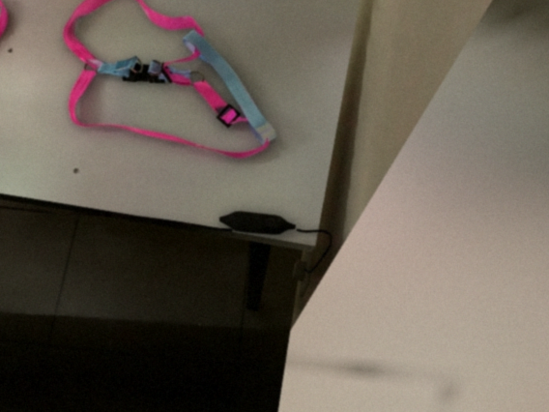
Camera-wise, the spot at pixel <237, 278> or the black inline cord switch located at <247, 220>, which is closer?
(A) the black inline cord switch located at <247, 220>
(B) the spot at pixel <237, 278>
(A)
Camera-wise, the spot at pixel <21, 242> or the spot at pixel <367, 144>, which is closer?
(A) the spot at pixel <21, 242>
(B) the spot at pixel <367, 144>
(B)
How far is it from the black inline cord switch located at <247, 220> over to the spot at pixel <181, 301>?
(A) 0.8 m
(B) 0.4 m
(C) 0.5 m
(A)
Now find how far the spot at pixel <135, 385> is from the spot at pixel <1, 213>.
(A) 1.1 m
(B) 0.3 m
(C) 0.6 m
(C)
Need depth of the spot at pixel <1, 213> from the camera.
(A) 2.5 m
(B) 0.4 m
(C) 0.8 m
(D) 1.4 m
(D)
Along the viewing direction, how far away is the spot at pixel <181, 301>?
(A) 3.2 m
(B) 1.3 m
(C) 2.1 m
(B)
